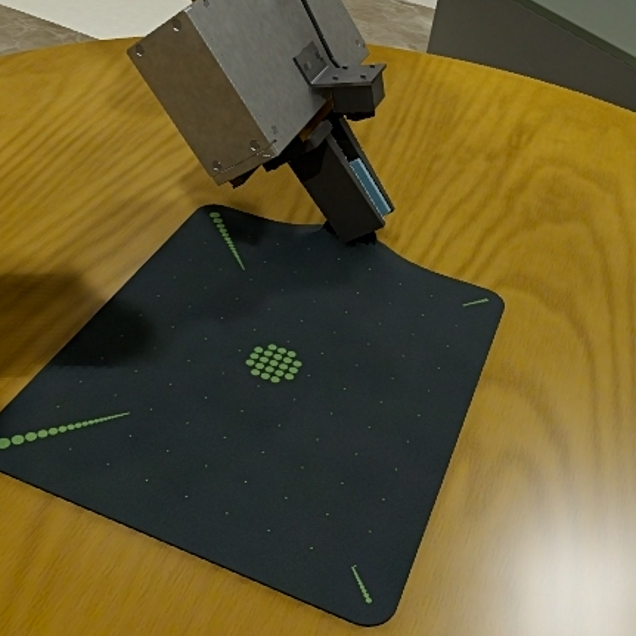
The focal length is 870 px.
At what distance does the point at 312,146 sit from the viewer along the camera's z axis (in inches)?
18.75

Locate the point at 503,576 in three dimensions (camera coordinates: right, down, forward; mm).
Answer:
(80, 111, 378)

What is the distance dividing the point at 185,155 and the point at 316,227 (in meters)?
0.133

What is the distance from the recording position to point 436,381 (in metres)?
0.466

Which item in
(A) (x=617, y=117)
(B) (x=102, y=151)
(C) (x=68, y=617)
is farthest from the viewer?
(A) (x=617, y=117)

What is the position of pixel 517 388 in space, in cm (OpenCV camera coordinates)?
(10.6, 3.8, 47.3)

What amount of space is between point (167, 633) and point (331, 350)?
0.610ft

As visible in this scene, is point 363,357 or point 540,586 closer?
point 540,586

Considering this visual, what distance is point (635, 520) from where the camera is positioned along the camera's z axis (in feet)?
1.355

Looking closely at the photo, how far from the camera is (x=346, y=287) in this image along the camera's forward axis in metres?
0.519

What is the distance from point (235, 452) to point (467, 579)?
11.8 cm

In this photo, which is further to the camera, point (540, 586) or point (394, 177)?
point (394, 177)

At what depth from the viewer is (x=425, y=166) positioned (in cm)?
65.2

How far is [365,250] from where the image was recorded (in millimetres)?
536

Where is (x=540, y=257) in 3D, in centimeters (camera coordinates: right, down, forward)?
(14.4, -3.9, 57.6)

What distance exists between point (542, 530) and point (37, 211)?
1.161ft

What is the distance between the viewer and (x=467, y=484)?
1.365ft

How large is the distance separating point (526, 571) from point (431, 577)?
0.043 m

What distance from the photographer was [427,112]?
2.370 feet

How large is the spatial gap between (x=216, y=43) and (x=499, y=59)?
6.251 feet

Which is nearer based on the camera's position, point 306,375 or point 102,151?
point 306,375

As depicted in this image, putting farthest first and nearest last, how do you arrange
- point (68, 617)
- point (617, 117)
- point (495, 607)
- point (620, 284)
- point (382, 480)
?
point (617, 117), point (620, 284), point (382, 480), point (495, 607), point (68, 617)

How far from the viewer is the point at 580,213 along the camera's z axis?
626 millimetres
